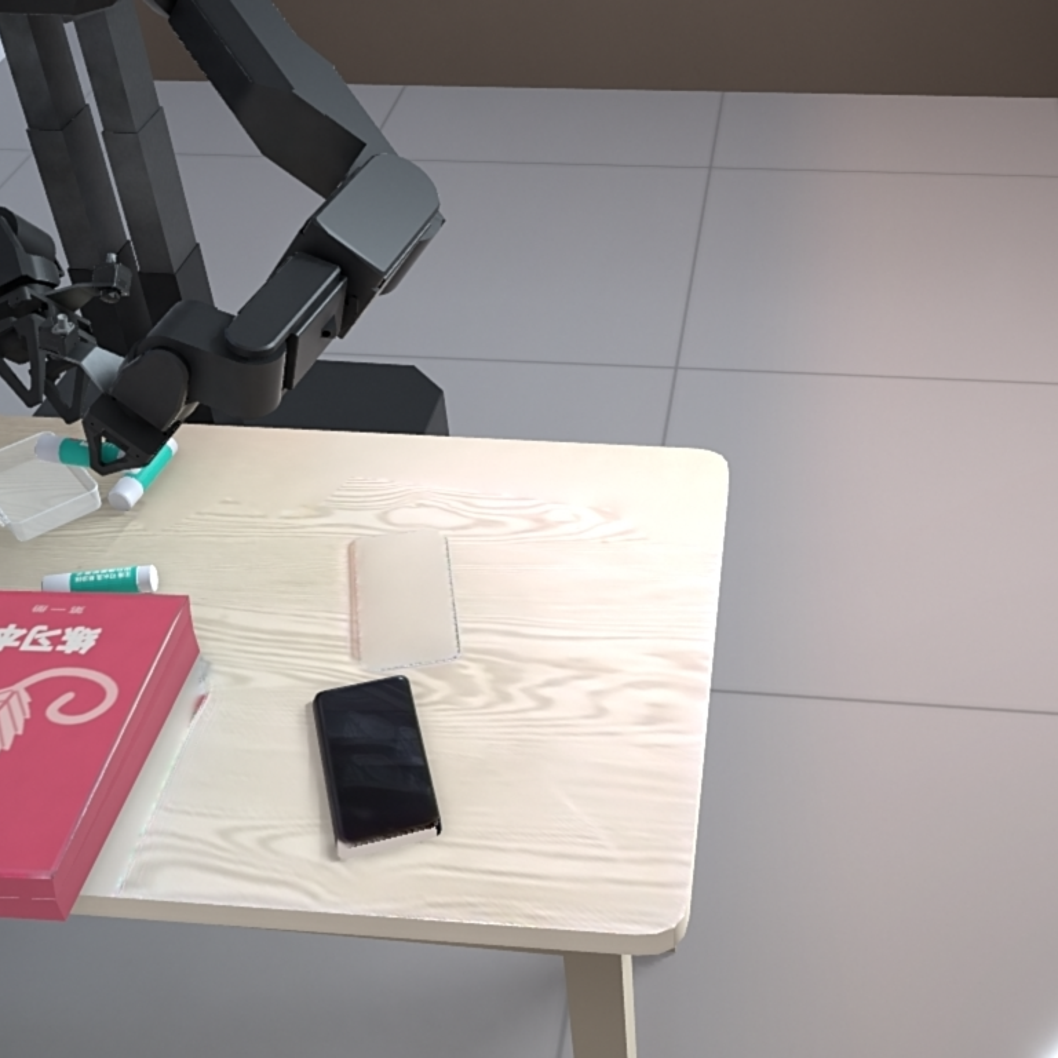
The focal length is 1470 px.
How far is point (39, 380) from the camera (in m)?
1.317
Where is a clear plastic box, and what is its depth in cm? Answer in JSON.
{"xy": [15, 477], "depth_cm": 147.6}
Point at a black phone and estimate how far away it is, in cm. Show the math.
Position in the image: (378, 734)
Opposite edges: (323, 777), (426, 755)
Apparent size = √((426 − 323)² + (777 − 755)²) = 105 px
Physical size ≈ 8.2 cm
Distance from the camera = focal length × physical size ÷ apparent size = 1470 × 8.2 ÷ 105 = 114.8 cm
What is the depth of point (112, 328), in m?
1.885
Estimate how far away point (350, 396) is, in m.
2.216
